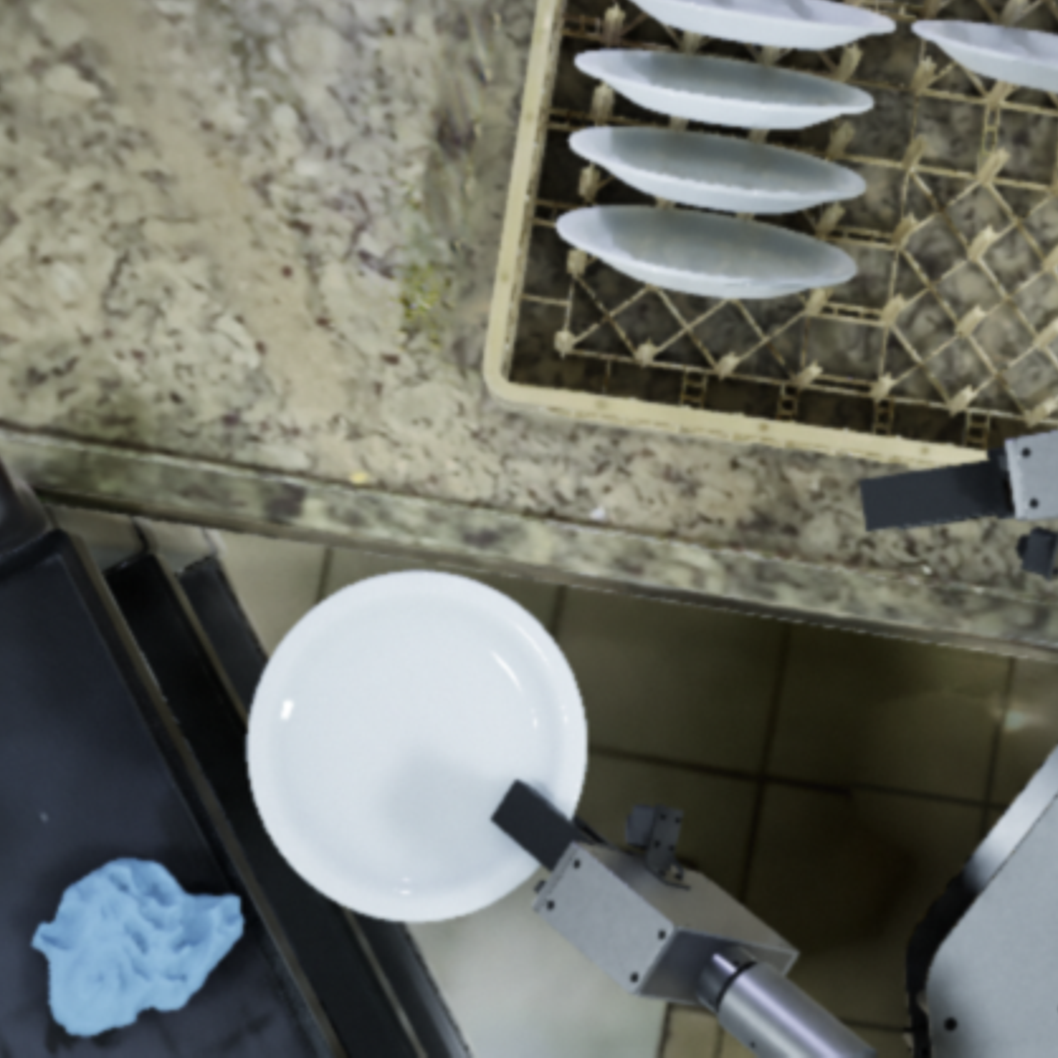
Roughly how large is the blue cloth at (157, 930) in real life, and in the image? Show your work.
Real span ≈ 12.9 cm
Edges: (48, 965), (240, 905)
Span in the image = √((240 - 48)² + (965 - 905)²) = 201 px
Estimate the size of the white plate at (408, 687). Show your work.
Real span ≈ 20.4 cm
Edges: (417, 572), (417, 920)
Span in the image = 920 - 572 = 348 px
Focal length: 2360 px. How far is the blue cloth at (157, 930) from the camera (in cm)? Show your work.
Depth = focal length × real span / span in the image = 2360 × 12.9 / 201 = 151.5 cm
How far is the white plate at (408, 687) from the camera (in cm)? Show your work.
Depth = focal length × real span / span in the image = 2360 × 20.4 / 348 = 138.3 cm
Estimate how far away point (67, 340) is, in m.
1.665
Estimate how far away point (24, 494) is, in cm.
157.3
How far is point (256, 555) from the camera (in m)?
2.494
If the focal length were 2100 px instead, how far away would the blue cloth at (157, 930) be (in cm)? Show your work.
Depth = focal length × real span / span in the image = 2100 × 12.9 / 201 = 134.8 cm
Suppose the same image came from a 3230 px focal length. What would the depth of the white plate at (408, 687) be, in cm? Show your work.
Depth = focal length × real span / span in the image = 3230 × 20.4 / 348 = 189.3 cm
